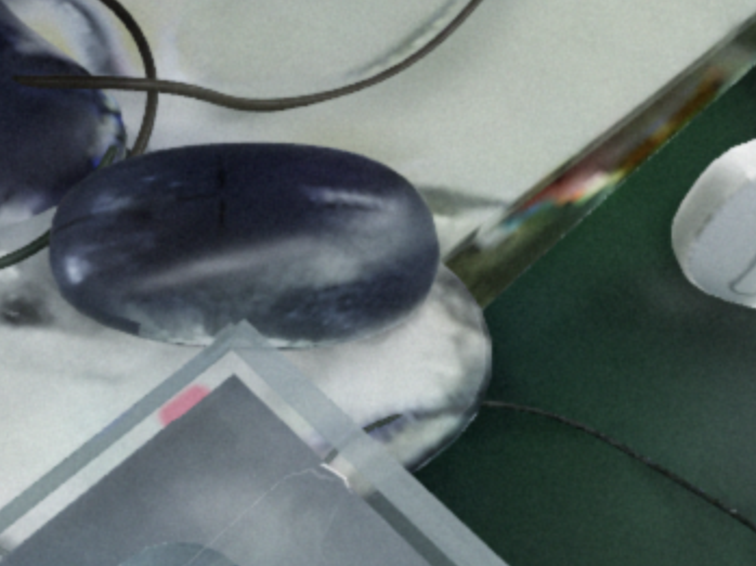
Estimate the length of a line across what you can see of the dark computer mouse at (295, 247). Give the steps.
True size ≈ 11.4 cm
Endpoints: (48, 247), (439, 247)
Size in pixels = 439 - 48 = 391 px
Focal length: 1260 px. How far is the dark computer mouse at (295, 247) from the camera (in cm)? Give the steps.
Depth = focal length * true size / size in pixels = 1260 * 11.4 / 391 = 36.7 cm
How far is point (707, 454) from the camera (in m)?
0.38
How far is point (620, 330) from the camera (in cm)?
40.8
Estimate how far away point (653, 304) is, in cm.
41.6
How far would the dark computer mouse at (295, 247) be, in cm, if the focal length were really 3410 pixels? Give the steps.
Depth = focal length * true size / size in pixels = 3410 * 11.4 / 391 = 99.4 cm
